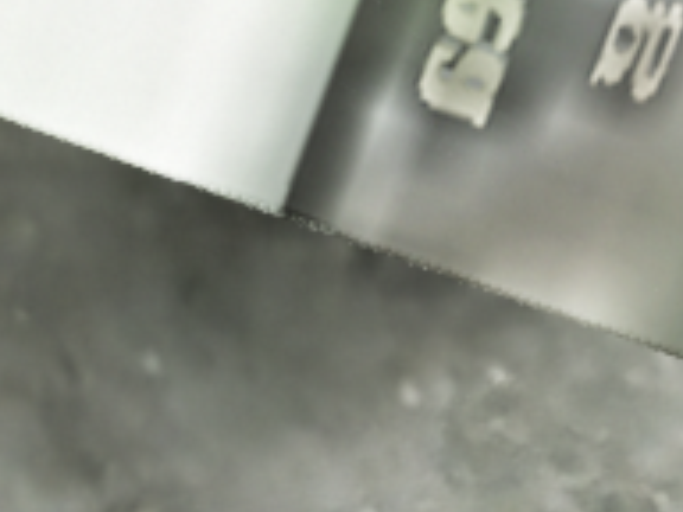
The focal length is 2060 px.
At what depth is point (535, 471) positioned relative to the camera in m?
0.291

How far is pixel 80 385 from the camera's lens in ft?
0.932

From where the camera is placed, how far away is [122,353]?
0.284 meters

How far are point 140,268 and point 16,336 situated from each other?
20 mm

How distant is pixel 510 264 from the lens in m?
0.199

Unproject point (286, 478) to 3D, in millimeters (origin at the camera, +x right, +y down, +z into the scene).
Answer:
(-8, 31, 289)

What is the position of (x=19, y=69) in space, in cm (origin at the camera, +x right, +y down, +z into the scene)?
(-3.0, -1.8, 19.2)

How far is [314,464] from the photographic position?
289 mm

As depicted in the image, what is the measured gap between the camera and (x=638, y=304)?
7.91 inches

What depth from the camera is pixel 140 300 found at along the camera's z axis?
11.13 inches

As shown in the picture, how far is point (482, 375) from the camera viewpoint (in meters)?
0.288

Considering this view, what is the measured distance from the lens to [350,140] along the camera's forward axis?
0.196m

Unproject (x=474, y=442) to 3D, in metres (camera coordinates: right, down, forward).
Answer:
(0.019, 0.026, 0.290)
